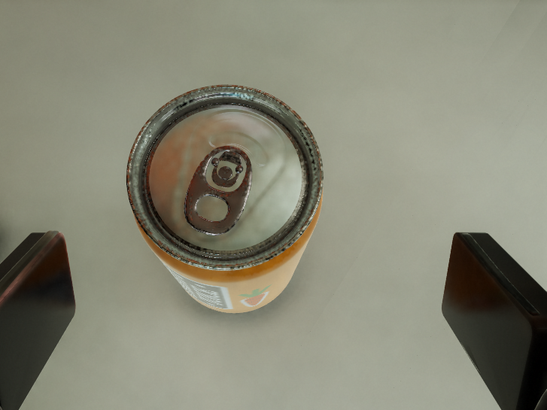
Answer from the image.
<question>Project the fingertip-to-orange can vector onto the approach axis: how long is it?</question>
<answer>1.0 cm</answer>
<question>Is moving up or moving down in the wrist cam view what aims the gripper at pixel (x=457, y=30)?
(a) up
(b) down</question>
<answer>(a)</answer>
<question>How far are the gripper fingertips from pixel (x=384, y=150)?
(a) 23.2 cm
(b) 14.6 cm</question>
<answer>(b)</answer>
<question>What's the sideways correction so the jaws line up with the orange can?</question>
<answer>0.3 cm left</answer>
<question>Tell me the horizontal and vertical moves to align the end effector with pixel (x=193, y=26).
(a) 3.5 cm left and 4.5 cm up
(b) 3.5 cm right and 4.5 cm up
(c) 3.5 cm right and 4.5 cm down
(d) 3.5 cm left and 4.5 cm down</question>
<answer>(a)</answer>
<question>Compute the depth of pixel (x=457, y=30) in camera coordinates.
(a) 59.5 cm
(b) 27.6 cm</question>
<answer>(b)</answer>
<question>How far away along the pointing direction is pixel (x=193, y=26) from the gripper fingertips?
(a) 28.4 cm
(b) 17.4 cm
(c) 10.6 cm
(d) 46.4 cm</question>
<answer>(b)</answer>
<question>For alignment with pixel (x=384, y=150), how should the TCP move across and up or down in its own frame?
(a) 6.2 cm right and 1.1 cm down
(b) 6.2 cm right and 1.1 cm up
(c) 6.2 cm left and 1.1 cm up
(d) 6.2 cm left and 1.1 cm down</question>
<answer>(a)</answer>
